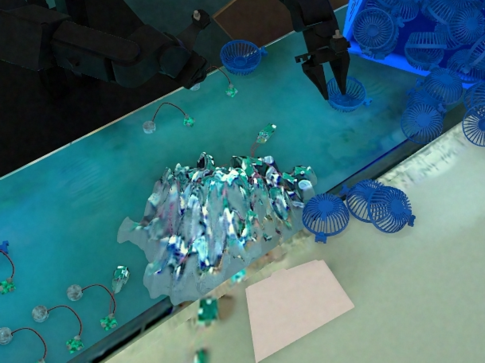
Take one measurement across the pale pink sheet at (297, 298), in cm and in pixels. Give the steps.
True size ~ 16.5 cm
Endpoints: (251, 325), (335, 277)
Size in pixels = sqrt((335 - 251)**2 + (325 - 277)**2) = 97 px
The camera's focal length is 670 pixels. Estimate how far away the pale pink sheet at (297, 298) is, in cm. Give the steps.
Depth = focal length * true size / size in pixels = 670 * 16.5 / 97 = 114.0 cm
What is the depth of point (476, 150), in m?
1.36
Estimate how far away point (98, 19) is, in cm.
214.6
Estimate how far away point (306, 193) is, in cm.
127.0
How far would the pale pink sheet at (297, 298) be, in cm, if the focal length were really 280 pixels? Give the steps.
Depth = focal length * true size / size in pixels = 280 * 16.5 / 97 = 47.6 cm
